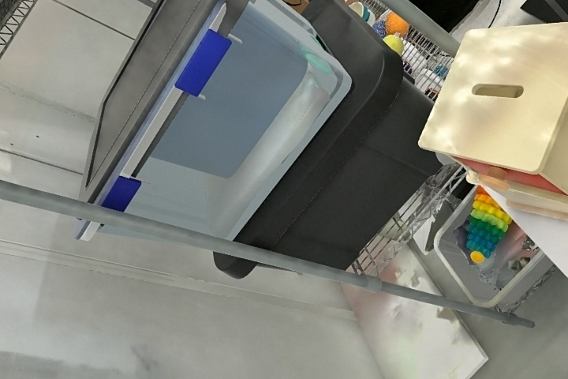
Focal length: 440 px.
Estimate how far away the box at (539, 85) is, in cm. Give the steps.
Physical span: about 19.0 cm
Edge pixels: (498, 190), (565, 22)
Apparent span = sqrt((565 - 498)^2 + (190 - 22)^2) = 181 px
Distance = focal length * physical span / apparent span = 440 * 19.0 / 181 = 46.2 cm
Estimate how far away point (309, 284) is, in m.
1.928
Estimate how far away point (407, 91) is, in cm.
80.2
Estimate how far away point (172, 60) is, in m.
0.630
